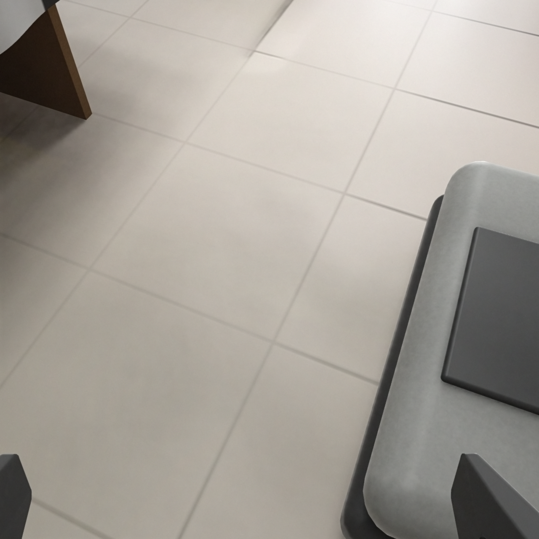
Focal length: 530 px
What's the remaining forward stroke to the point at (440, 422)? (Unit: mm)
The point at (440, 422) is 266 mm ahead.

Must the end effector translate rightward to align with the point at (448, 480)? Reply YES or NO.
YES

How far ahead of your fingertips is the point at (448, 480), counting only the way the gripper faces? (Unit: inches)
Approximately 9 in.

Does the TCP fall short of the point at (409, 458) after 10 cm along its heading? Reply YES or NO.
YES

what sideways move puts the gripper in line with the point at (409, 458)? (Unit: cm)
Looks like 13 cm to the right.

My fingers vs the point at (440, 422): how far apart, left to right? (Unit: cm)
16 cm to the right to line up with the point at (440, 422).

